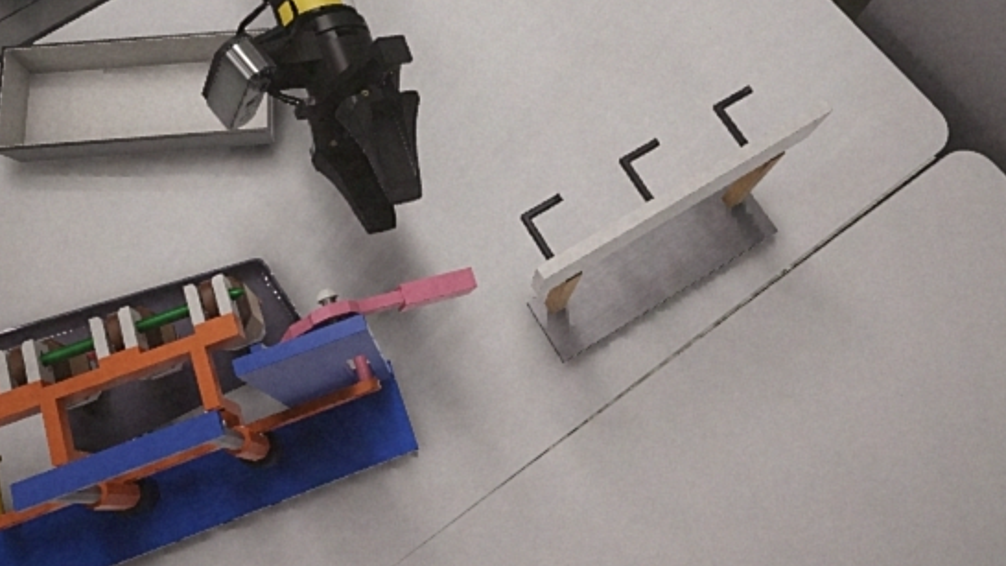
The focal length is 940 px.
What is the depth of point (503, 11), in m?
0.898
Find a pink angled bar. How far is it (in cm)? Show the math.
Location: (450, 288)
Opposite edges: (289, 327), (475, 278)
Size in the image = √((475 - 289)² + (327 - 278)²) = 192 px
Physical size ≈ 12.3 cm
Distance = focal length · physical size / size in the image = 940 · 12.3 / 192 = 60.2 cm
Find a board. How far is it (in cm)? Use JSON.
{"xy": [695, 236], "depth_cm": 81.1}
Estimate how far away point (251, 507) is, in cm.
72.6
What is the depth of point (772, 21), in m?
0.898
